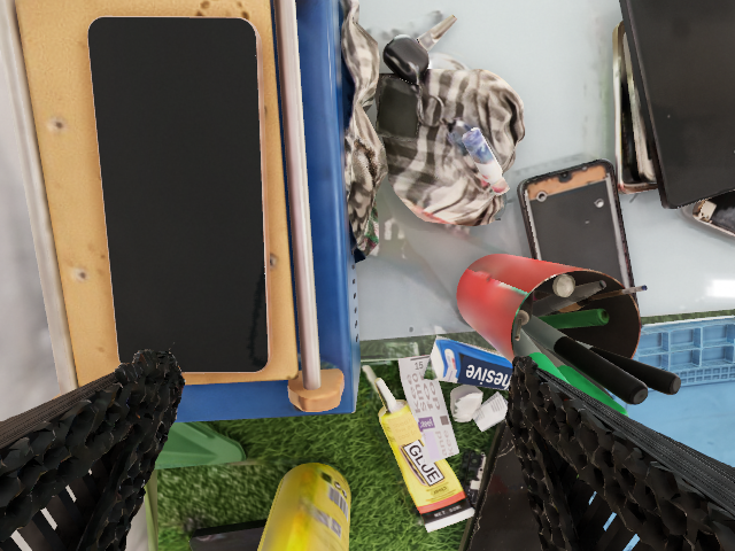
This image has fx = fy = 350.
> Tell me whether the checkered cloth at <442, 157> is closer to the camera than the smartphone at <210, 299>.
no
> Tell me whether the key at <408, 55> is closer to the camera than the surface at <640, 463>.
no
> Tell me whether the surface at <138, 378> is closer to the camera than the surface at <191, 5>.
yes
> Tell me whether the surface at <263, 18> is closer to the camera than the surface at <554, 210>.
yes
> What is the direct line distance between the checkered cloth at <442, 157> and the smartphone at <210, 299>? (in inches)
I'd say 7.3 inches.
> What's the camera depth reading for the surface at <594, 184>? (in inches)
I'd estimate 10.8 inches.
> 5 inches: is the surface at <451, 155> farther than that from the camera?
yes
